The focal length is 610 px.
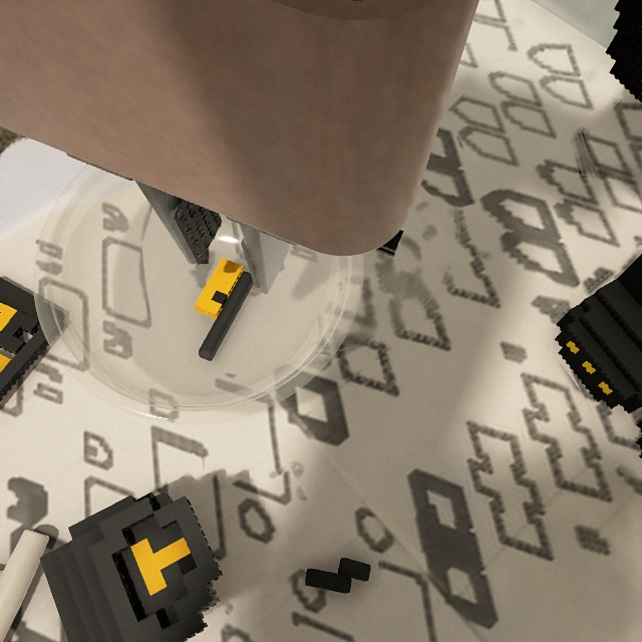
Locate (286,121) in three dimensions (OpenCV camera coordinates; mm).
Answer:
(-7, -40, 121)

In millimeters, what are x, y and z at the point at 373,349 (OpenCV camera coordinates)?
(28, 15, 324)

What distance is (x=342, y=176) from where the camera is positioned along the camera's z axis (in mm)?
135

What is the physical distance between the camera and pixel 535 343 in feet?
1.086

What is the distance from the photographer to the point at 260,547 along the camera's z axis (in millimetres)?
279

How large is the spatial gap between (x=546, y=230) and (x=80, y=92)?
0.948 ft

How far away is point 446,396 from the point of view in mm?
315

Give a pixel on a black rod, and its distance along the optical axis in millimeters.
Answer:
[231,313], 319 millimeters

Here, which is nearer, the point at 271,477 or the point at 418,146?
the point at 418,146

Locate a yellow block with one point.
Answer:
(215,286)

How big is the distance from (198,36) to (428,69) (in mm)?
41

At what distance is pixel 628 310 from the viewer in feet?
0.998

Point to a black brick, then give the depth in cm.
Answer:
(330,581), 26.8 cm

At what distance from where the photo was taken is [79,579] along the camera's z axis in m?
0.228

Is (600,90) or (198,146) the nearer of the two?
(198,146)

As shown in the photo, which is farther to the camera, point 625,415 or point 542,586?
point 625,415

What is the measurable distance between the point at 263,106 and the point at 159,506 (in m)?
0.170

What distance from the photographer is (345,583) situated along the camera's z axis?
0.880 ft

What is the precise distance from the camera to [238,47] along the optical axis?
4.16 inches

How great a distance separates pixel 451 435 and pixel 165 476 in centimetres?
14.2
